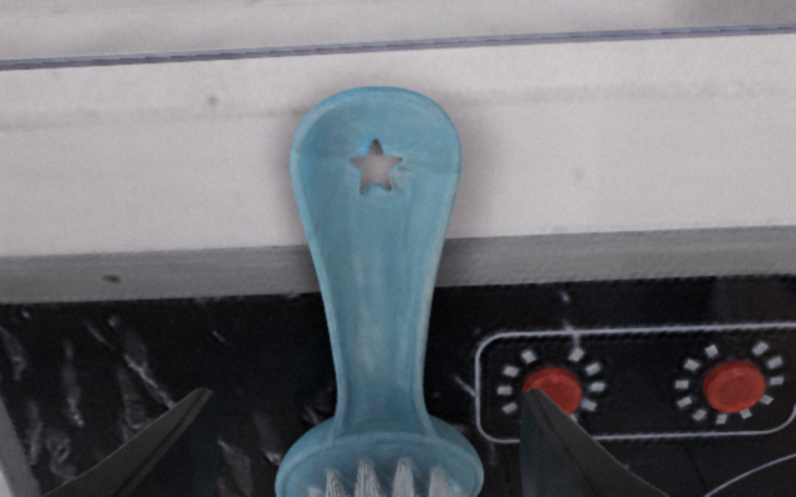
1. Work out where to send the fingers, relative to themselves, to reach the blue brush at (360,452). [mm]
It needs 3 mm left, 15 mm down and 24 mm forward.
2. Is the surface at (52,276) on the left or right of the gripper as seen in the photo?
It's left for the surface at (52,276).
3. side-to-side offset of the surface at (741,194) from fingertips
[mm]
67 mm right or so.
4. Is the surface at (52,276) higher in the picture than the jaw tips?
Yes.
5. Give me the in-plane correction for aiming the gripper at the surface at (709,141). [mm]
Just 59 mm right and 42 mm up.
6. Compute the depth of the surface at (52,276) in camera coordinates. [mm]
The depth is 141 mm.
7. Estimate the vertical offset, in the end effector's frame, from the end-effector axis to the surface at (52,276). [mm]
Just 17 mm up.
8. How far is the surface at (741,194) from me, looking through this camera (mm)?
138 mm.
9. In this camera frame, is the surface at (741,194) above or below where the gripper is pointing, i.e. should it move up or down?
Up from the camera's view.
